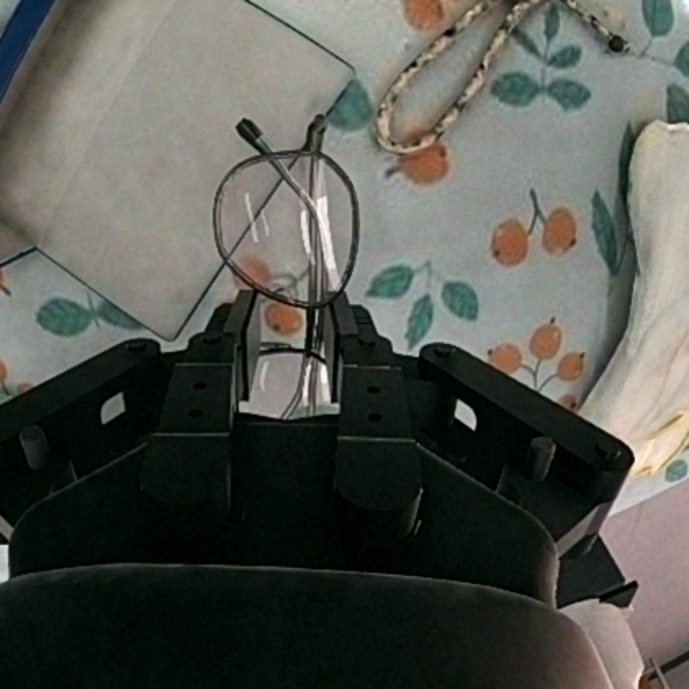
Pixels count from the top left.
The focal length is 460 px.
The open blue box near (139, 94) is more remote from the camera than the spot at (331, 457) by 9 centimeters.
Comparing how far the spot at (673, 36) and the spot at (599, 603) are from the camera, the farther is the spot at (599, 603).
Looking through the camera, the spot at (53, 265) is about 20 centimeters away.
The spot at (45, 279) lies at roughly 20 centimeters from the camera.
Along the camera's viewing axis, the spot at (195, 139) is 18 centimeters out.
